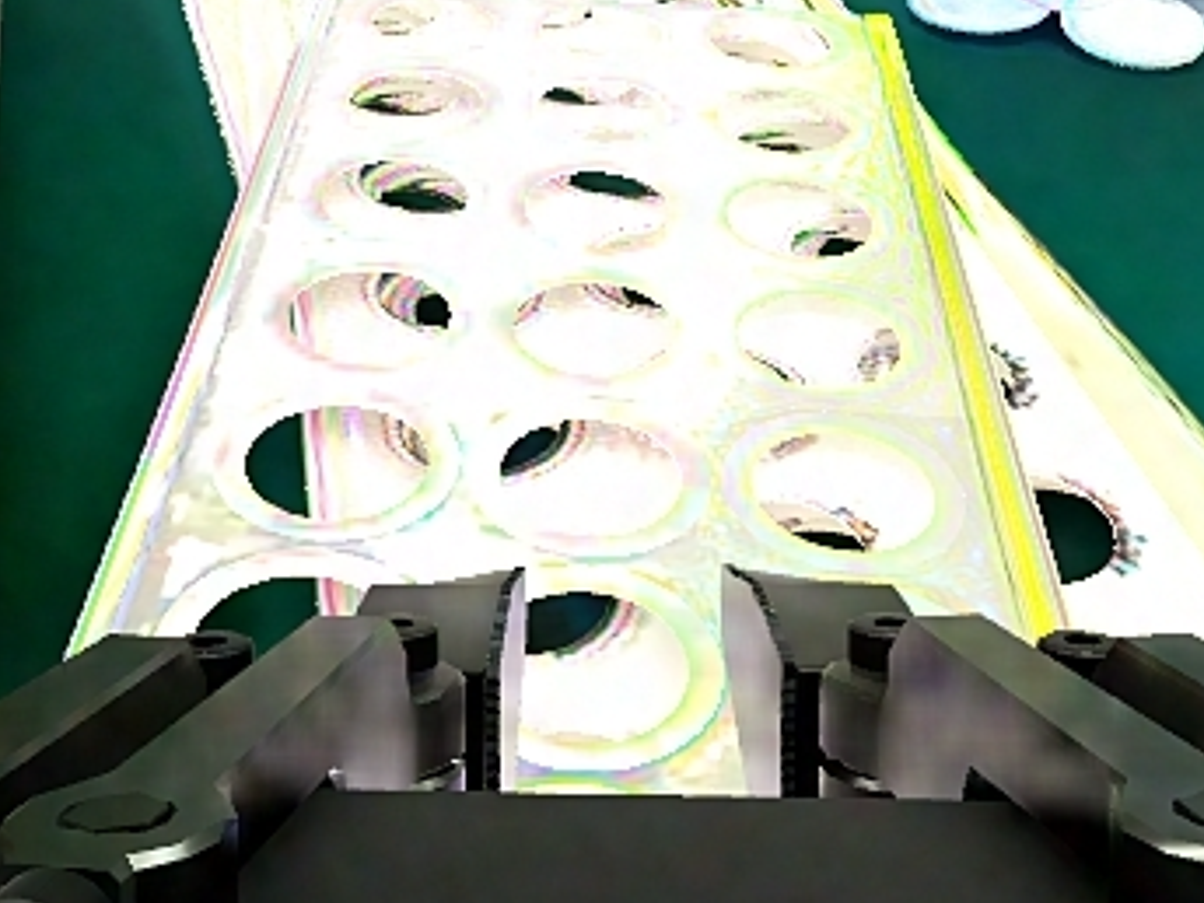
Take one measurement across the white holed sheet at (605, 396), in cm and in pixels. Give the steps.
Physical size ~ 12.1 cm
Edge pixels: (175, 373), (1011, 419)
Size in the image = sqrt((1011 - 175)**2 + (419 - 373)**2) = 837 px
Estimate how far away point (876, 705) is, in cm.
12.0
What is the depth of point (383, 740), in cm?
11.2
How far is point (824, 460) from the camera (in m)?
0.248
